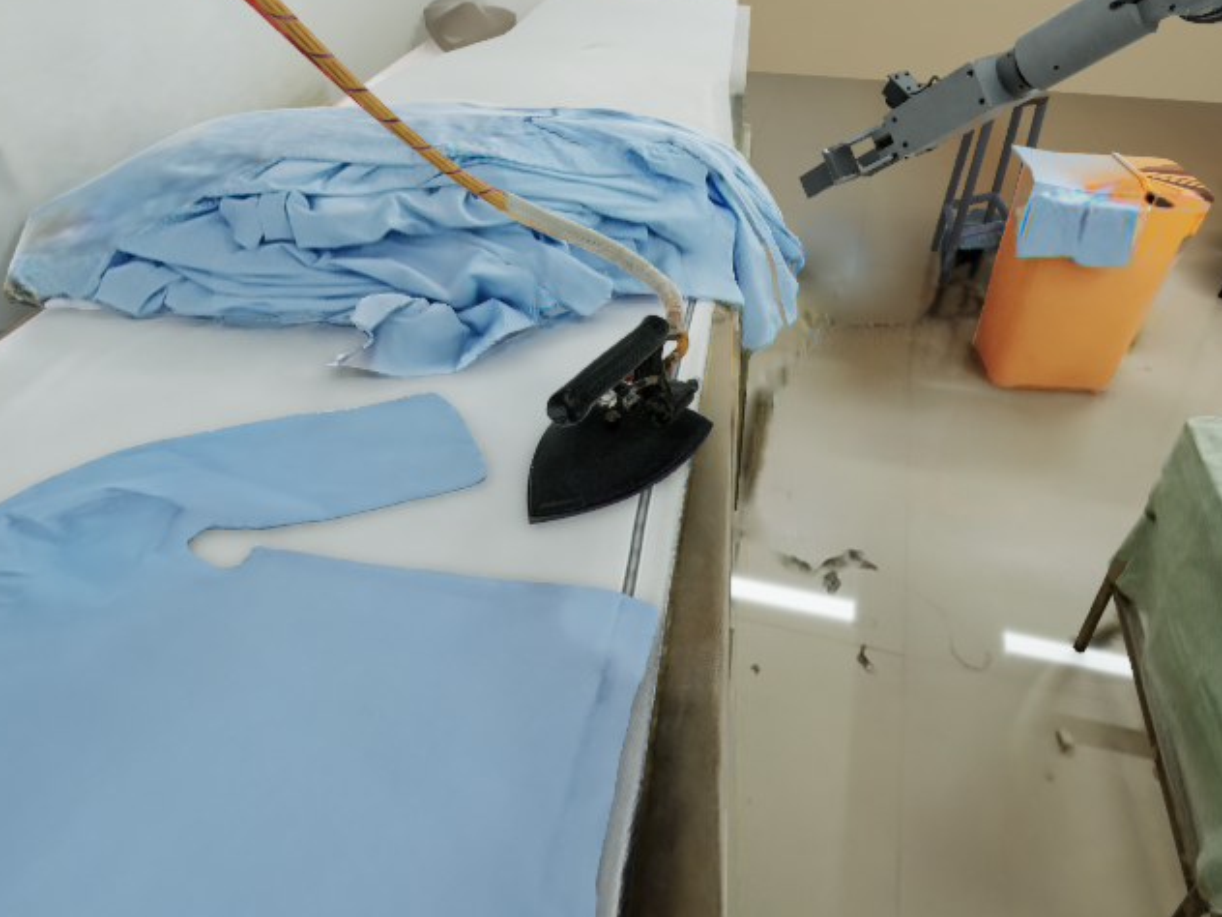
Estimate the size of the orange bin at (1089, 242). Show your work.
Real size ≈ 69.0 cm
Edges: (1069, 390), (1116, 152)
Size in pixels = √((1116 − 1069)² + (390 − 152)²) = 243 px
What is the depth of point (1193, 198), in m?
1.949
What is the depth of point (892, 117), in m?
0.675
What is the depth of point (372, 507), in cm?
67.6
